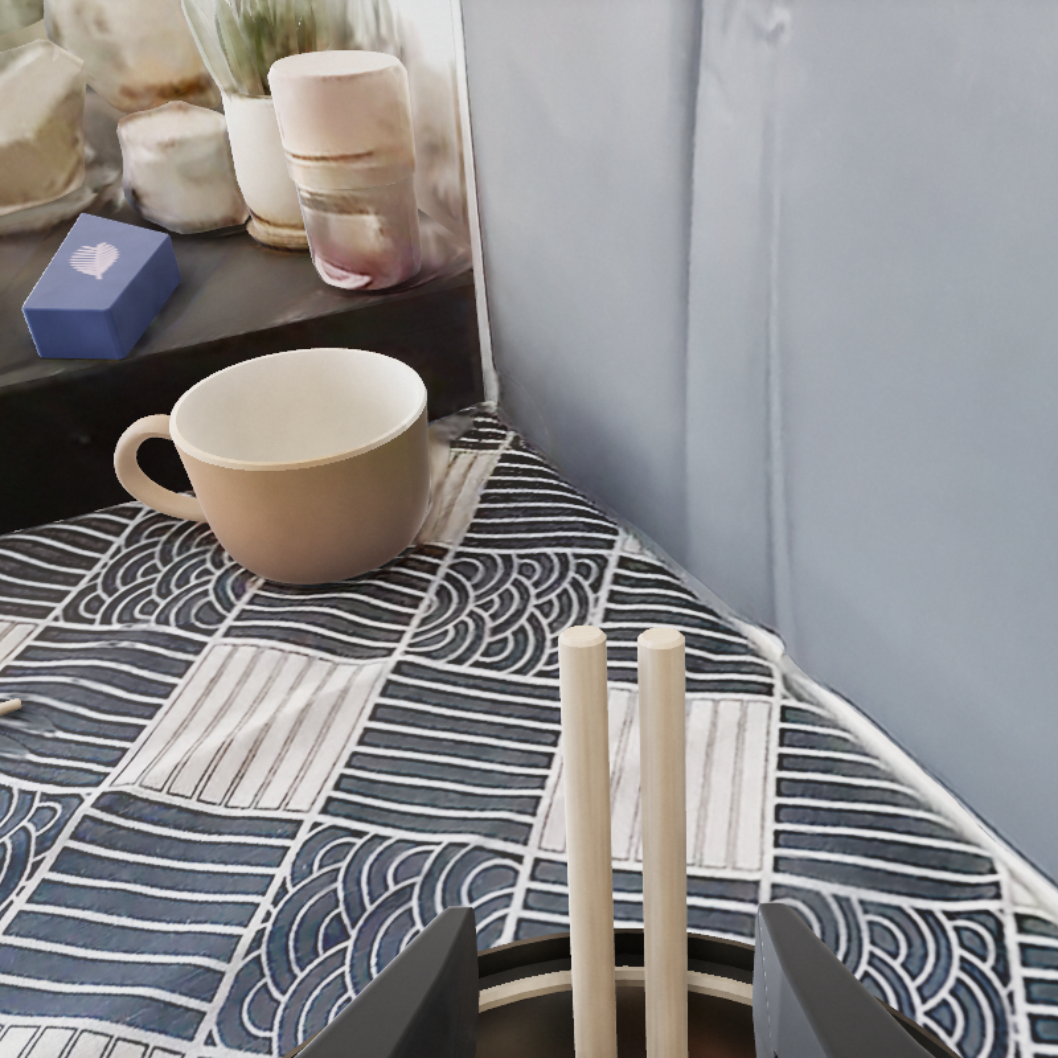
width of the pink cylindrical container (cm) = 6.1
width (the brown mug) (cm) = 13.4
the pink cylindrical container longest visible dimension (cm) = 11.4
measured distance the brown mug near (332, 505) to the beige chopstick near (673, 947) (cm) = 32.6
